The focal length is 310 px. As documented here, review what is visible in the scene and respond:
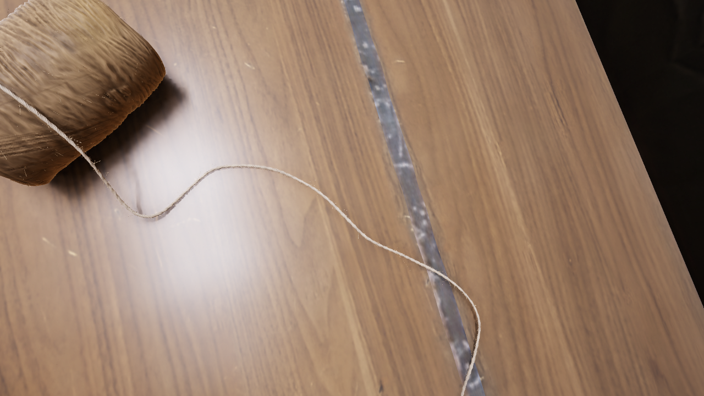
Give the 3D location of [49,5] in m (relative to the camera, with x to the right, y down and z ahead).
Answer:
(-0.162, -0.103, 0.166)

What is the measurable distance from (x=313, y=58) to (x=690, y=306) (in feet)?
1.414

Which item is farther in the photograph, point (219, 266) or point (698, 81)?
point (698, 81)

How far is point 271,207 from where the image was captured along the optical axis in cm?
23.5

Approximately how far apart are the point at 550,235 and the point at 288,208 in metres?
0.238

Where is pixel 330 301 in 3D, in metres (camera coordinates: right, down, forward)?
(-0.016, 0.077, 0.231)

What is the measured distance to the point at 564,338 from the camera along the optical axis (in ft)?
0.874

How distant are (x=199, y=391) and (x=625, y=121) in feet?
1.524

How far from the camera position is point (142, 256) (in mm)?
210

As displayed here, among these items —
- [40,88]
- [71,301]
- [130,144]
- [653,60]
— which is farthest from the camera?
[653,60]

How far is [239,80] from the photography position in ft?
0.818

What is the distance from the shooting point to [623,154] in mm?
323

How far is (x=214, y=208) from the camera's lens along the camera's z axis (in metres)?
0.226

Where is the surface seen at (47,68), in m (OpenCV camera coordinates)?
(-0.161, -0.068, 0.163)

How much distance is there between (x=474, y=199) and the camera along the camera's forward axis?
274mm

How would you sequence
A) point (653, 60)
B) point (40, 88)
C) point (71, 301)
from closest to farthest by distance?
point (40, 88) < point (71, 301) < point (653, 60)

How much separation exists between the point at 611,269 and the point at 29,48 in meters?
0.455

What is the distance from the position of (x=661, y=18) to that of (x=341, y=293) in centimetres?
38.0

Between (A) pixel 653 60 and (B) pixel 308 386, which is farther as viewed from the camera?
(A) pixel 653 60

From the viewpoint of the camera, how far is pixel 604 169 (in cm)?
31.3

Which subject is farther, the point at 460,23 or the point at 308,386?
the point at 460,23

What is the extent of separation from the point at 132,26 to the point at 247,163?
0.139 m

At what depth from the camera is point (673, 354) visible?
287 millimetres
